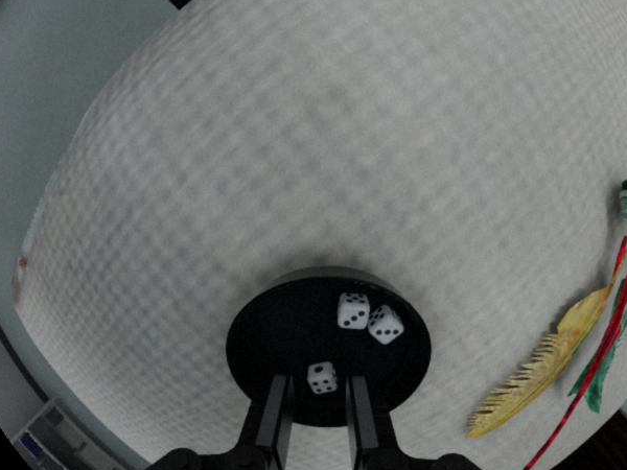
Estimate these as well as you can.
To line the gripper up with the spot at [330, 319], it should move 5 mm right and 28 mm up.
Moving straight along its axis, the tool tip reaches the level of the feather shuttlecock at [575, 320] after 16 mm.
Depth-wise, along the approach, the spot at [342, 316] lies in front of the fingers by 10 mm.
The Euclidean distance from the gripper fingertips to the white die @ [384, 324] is 42 mm.
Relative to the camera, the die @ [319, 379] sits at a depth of 99 mm.
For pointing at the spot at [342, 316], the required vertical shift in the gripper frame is up.
